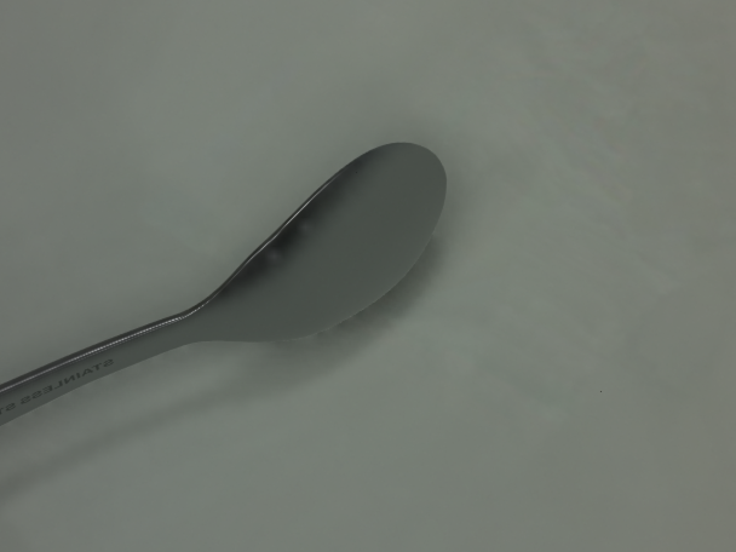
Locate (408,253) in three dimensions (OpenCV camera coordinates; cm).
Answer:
(0.6, -0.3, 44.4)

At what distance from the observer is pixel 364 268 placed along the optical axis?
43.7 centimetres

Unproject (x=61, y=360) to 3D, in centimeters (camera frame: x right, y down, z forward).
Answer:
(-4.2, 1.1, 42.5)

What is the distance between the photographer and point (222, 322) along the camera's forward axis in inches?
16.91

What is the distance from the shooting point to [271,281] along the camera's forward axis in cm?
42.7

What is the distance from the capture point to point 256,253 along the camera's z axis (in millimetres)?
425

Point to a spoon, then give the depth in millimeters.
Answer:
(396, 184), 434 millimeters

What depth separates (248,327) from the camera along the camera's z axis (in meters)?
0.432

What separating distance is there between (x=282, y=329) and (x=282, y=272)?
0.43 inches

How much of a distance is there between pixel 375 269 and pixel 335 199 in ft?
0.053

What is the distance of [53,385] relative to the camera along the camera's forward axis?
42.6cm

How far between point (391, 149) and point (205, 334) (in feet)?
0.118

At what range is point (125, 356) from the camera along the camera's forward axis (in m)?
0.428

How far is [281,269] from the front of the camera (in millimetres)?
427
